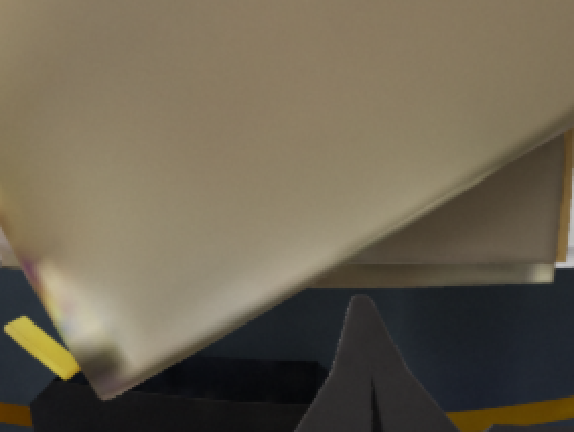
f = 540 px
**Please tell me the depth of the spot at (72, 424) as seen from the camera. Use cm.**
91.7 centimetres

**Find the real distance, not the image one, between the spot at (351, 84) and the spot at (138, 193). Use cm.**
12.3 centimetres

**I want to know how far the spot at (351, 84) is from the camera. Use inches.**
10.4 inches

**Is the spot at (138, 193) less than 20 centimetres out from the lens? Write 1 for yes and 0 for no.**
0

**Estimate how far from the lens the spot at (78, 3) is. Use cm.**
26.9 centimetres

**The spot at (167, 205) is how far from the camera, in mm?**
275 millimetres

